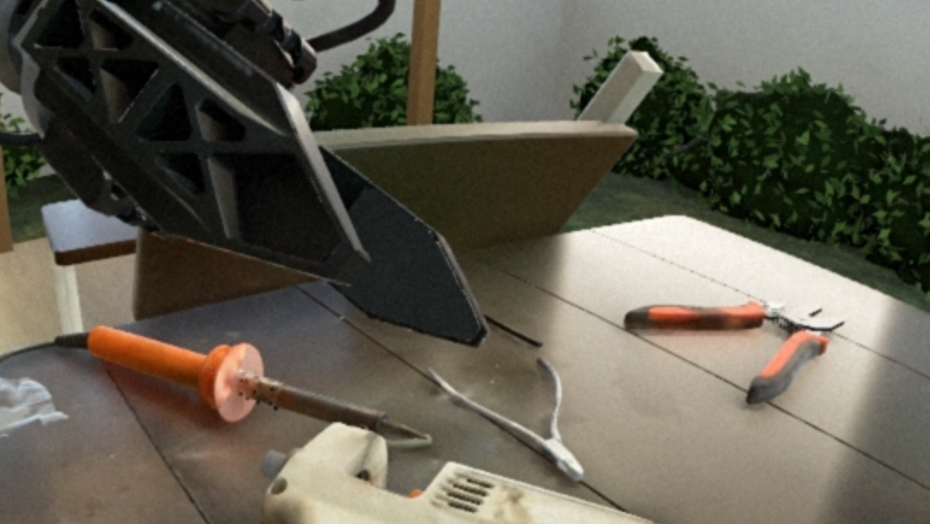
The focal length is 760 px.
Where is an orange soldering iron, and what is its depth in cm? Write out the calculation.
Pixel: (212, 374)
Edges: (227, 420), (258, 350)
Size in pixels = √((258 − 227)² + (420 − 350)²) = 77 px
Physical size ≈ 3.6 cm
Depth = focal length × physical size ÷ size in pixels = 760 × 3.6 ÷ 77 = 35.5 cm
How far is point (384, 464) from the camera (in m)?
0.289
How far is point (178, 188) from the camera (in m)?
0.104
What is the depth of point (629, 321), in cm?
47.4
